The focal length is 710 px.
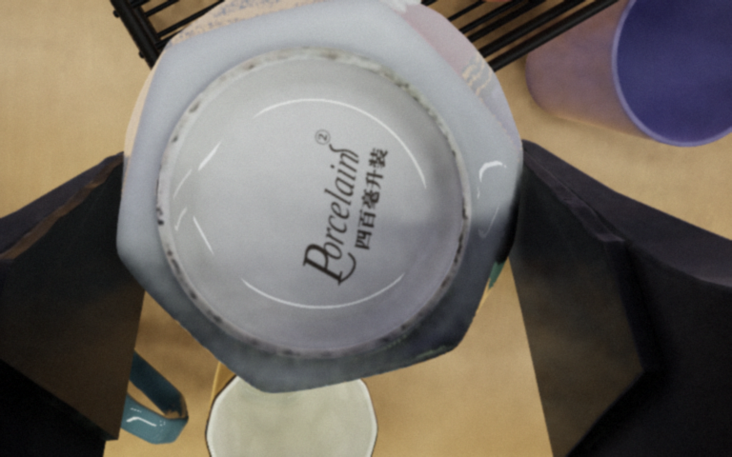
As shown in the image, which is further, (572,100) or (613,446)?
(572,100)

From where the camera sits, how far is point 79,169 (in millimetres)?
418

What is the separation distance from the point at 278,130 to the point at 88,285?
4.0 centimetres

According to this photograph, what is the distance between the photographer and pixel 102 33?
16.08 inches

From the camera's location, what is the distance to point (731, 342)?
0.067m

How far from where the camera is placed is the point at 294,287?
0.110 m

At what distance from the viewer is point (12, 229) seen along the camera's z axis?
0.101 meters

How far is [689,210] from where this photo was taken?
1.650 ft

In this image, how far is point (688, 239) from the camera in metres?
0.089

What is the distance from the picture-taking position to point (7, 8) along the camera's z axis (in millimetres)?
397

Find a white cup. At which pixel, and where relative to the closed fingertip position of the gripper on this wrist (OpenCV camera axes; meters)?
[323,116], offset (0.003, 0.001, -0.034)

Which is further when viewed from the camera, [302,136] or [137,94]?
[137,94]

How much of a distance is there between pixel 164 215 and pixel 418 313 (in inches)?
1.60

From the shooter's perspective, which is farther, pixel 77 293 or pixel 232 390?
pixel 232 390

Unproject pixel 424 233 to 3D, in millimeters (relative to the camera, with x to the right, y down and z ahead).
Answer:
(9, 1, 109)

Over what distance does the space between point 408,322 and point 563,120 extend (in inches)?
15.56

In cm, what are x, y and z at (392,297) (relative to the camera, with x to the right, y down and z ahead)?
(0.4, 1.1, 11.0)

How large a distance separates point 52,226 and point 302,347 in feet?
0.132
